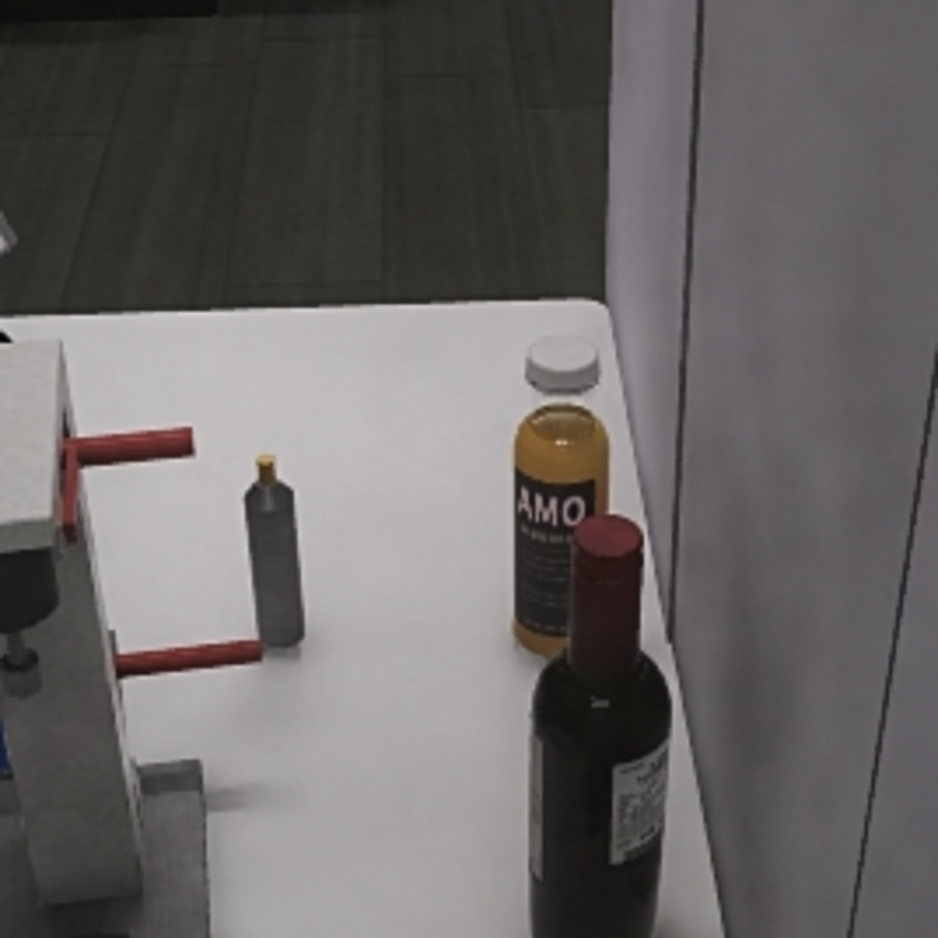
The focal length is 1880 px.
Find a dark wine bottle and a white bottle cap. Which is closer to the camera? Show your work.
Dark wine bottle: at (582, 911), depth ≈ 84.9 cm
White bottle cap: at (565, 376), depth ≈ 96.4 cm
Compare the depths: 84.9 < 96.4
Closer: dark wine bottle
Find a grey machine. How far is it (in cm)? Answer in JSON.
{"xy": [12, 488], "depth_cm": 68.0}
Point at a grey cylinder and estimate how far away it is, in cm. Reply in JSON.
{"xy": [274, 568], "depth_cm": 104.4}
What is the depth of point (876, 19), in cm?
53.6
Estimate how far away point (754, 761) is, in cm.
79.1
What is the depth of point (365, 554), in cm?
115.0
